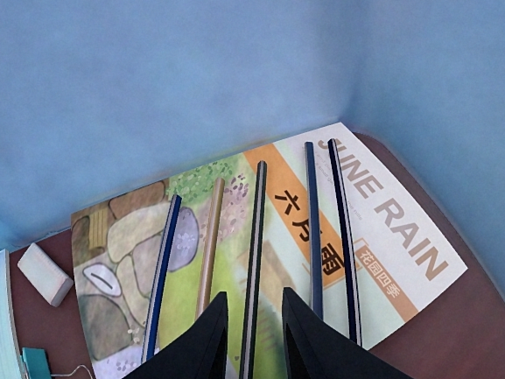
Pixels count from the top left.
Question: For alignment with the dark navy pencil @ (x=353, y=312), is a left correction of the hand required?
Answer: No

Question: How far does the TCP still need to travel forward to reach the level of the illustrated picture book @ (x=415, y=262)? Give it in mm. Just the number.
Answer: 42

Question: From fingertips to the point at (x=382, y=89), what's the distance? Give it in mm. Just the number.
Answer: 211

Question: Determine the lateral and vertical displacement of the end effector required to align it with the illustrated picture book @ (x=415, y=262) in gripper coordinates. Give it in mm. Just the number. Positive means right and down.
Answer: 105, 19

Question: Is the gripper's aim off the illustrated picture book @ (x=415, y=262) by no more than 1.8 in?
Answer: No

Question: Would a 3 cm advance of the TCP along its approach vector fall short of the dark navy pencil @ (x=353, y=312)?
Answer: No

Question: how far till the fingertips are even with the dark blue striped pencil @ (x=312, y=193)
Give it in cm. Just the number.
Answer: 8.4

